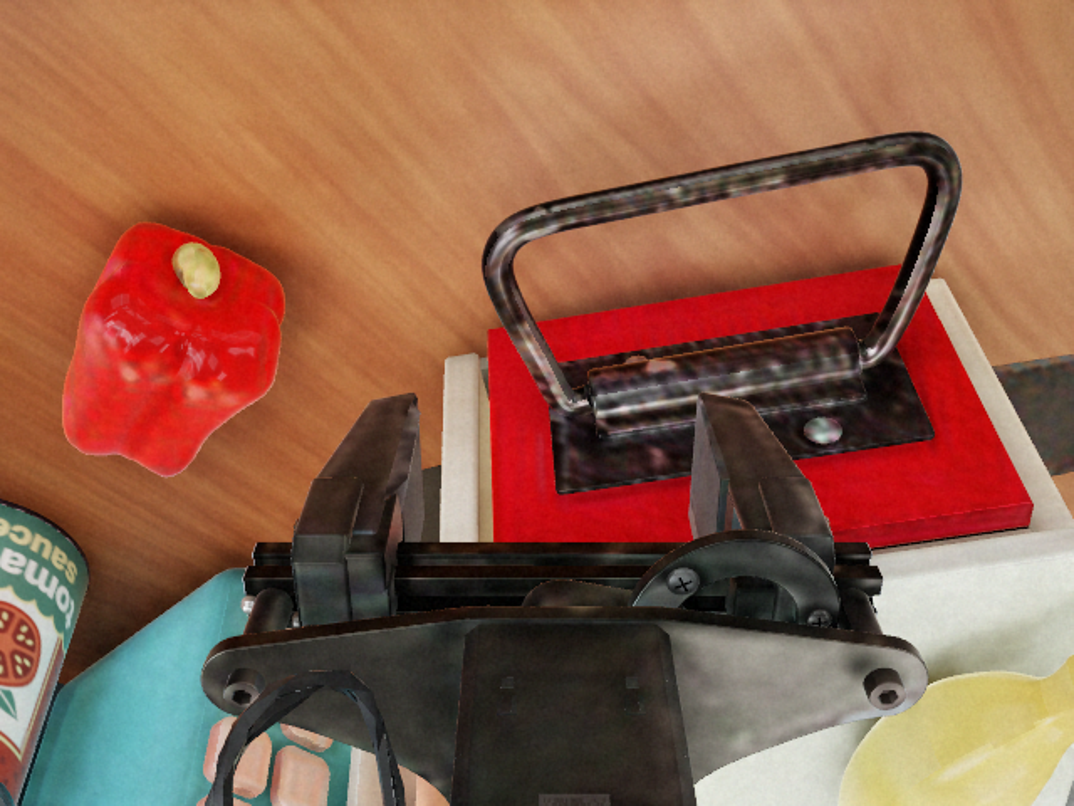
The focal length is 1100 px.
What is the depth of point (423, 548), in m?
0.18
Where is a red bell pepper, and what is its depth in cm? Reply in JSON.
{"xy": [192, 321], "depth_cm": 25.3}
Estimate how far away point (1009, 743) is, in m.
0.21
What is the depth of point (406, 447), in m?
0.19
